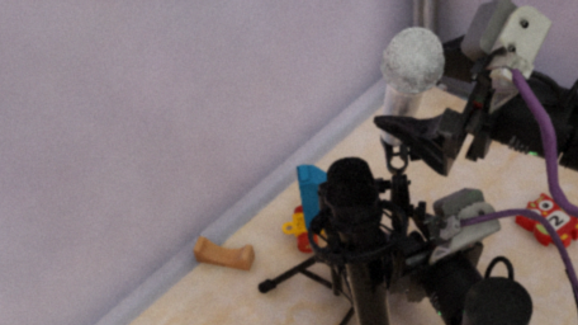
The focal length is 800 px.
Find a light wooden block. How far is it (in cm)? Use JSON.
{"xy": [230, 257], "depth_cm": 106.4}
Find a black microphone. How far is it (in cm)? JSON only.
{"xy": [374, 314], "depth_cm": 83.0}
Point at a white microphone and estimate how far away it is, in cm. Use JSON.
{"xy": [402, 67], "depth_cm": 62.5}
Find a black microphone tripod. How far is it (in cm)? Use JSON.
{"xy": [363, 250], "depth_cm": 77.3}
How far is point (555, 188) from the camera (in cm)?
52.6
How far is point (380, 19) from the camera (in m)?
1.161
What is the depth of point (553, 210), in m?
0.998
